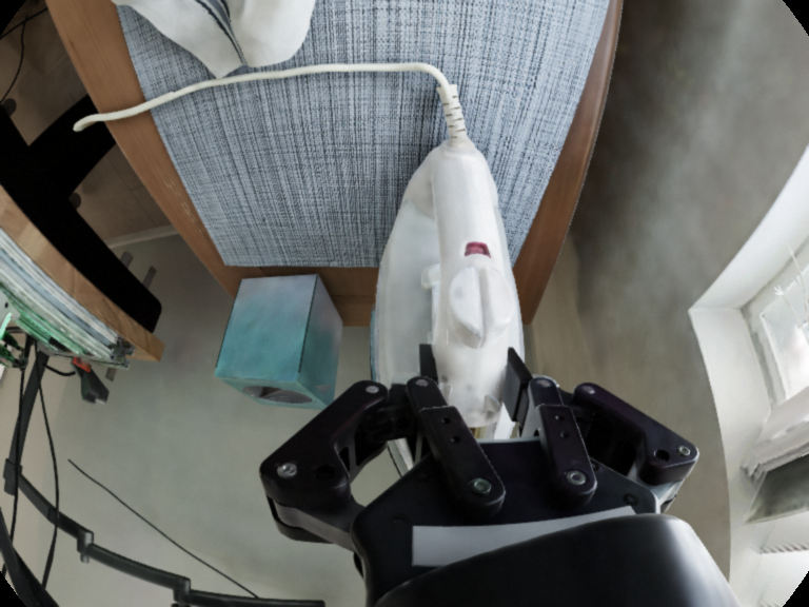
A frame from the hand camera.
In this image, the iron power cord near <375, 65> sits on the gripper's left.
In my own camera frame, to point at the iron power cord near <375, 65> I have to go up.
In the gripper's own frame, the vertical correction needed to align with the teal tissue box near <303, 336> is 5.0 centimeters down.
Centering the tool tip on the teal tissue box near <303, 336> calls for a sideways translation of 13.8 centimeters to the left.
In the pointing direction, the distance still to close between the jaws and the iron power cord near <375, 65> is 5.3 centimeters.
